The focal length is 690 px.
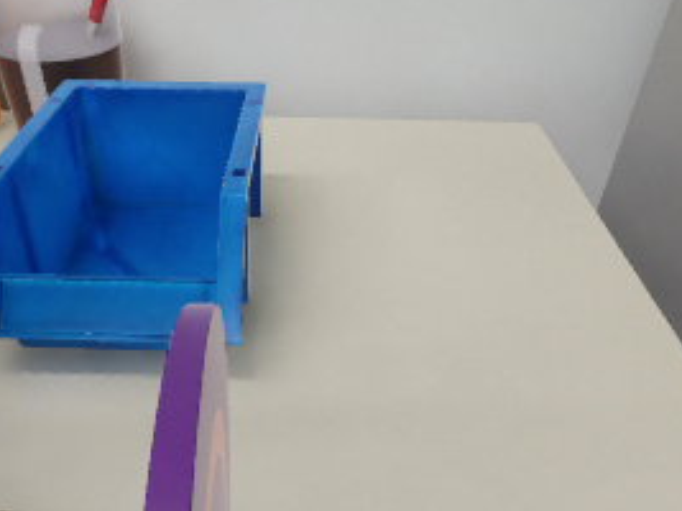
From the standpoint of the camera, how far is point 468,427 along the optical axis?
0.29 meters

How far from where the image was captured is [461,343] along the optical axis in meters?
0.34

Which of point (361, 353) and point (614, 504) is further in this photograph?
point (361, 353)

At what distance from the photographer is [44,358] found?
0.31 metres

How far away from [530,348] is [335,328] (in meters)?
0.09

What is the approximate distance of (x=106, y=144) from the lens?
0.41 m

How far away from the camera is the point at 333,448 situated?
10.94 inches

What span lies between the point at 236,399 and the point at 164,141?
184 mm

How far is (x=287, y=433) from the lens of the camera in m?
0.28

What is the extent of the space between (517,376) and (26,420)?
0.22 meters

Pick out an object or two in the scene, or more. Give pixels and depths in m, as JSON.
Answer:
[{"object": "blue bin", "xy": [103, 177], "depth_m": 0.419}]

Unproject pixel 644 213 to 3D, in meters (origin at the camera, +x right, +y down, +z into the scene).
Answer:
(0.260, -0.035, 0.639)

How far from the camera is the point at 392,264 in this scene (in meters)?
0.40

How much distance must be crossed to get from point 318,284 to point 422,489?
5.45 inches

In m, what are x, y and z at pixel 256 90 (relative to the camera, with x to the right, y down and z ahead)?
(-0.050, -0.094, 0.395)

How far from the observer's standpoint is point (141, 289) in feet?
0.93
